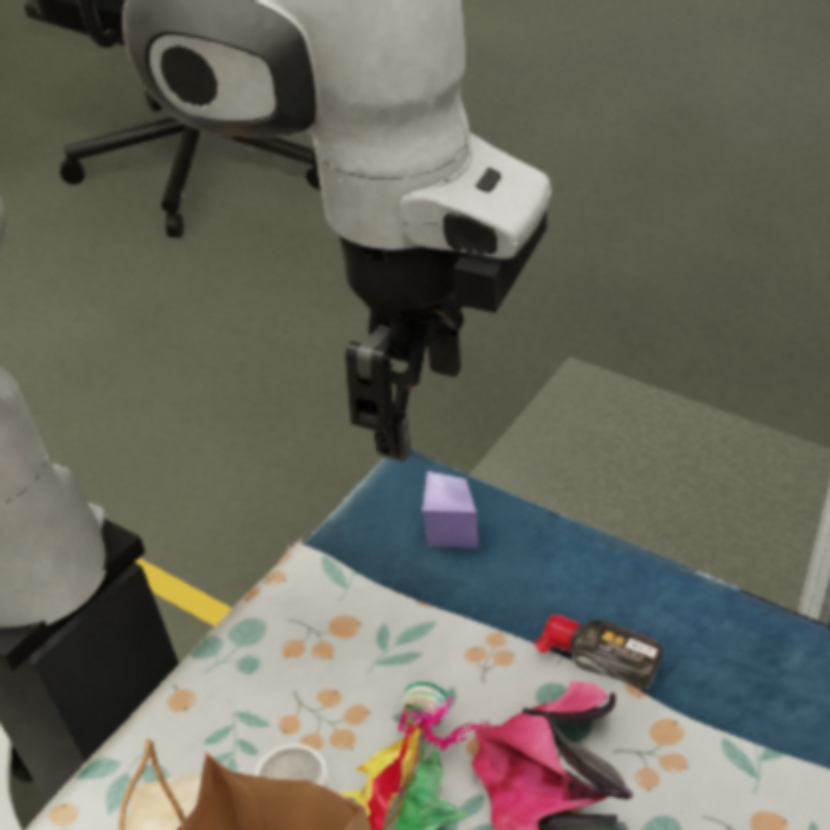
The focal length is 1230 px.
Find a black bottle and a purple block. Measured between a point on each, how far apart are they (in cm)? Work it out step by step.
Black bottle: pixel (631, 655), depth ≈ 108.9 cm
Purple block: pixel (444, 501), depth ≈ 118.5 cm
Gap across the image ≈ 22.5 cm
Depth gap = 118.5 - 108.9 = 9.6 cm
Total distance = sqrt(gap across the image^2 + depth gap^2) = sqrt(22.5^2 + 9.6^2) = 24.5 cm
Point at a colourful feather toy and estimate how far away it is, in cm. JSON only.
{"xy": [420, 797], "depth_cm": 97.4}
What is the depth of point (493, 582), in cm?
118.8
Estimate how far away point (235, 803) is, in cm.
81.1
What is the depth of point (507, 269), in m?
0.71
